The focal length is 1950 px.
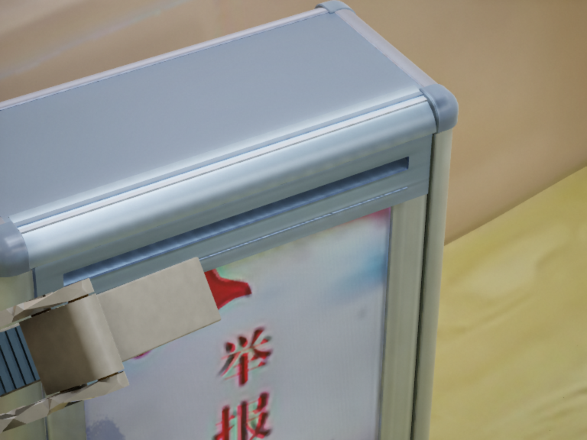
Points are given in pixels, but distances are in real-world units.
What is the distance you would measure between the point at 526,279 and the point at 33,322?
2.158 feet

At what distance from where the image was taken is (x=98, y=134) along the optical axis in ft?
2.561

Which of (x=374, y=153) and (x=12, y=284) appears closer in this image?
(x=12, y=284)

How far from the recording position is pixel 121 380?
52.8 centimetres

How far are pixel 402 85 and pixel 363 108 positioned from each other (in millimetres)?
24

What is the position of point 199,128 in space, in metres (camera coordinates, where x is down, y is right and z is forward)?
(-0.037, -0.038, 0.785)

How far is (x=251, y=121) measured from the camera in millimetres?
790

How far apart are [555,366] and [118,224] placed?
42.5 centimetres

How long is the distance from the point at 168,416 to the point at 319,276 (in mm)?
87

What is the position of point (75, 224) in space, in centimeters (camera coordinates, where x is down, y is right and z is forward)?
(0.2, -8.3, 73.9)

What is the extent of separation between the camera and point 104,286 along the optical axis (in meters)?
0.756

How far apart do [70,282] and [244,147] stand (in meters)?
0.089

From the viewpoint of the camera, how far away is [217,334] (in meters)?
0.808

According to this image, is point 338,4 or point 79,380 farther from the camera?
point 338,4

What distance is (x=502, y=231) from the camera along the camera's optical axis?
1.199 metres

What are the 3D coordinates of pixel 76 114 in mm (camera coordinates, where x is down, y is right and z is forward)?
(-43, -88, 792)

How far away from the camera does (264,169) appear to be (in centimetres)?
77.2

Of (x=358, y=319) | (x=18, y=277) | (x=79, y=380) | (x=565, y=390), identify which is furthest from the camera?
(x=565, y=390)

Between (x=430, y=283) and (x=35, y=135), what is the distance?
192mm

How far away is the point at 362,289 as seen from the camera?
33.09 inches

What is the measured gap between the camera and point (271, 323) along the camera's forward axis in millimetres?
822

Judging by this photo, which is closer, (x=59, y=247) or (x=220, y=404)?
(x=59, y=247)

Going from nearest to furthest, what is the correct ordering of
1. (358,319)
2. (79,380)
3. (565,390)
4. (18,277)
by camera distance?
(79,380)
(18,277)
(358,319)
(565,390)
